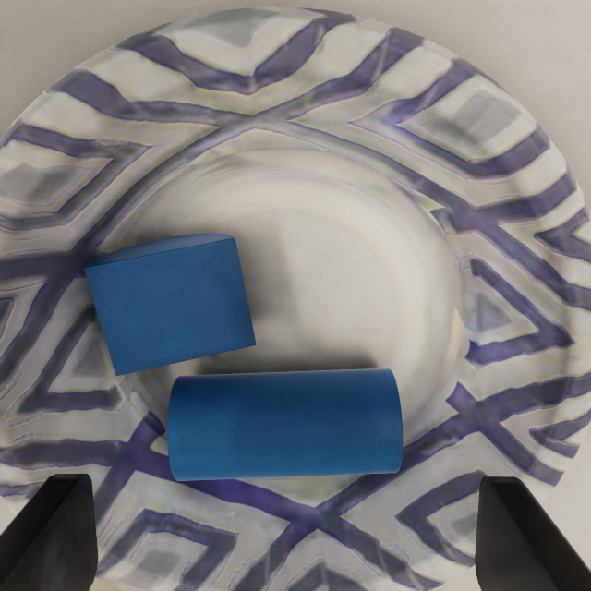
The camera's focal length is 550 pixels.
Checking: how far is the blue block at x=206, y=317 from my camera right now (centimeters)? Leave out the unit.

14

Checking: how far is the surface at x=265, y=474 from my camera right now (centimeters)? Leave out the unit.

14

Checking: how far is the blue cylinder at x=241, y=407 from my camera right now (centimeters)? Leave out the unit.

14

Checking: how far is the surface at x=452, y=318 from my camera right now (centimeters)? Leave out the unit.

16

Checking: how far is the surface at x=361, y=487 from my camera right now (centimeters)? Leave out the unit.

16

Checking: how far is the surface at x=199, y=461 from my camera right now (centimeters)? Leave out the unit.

14

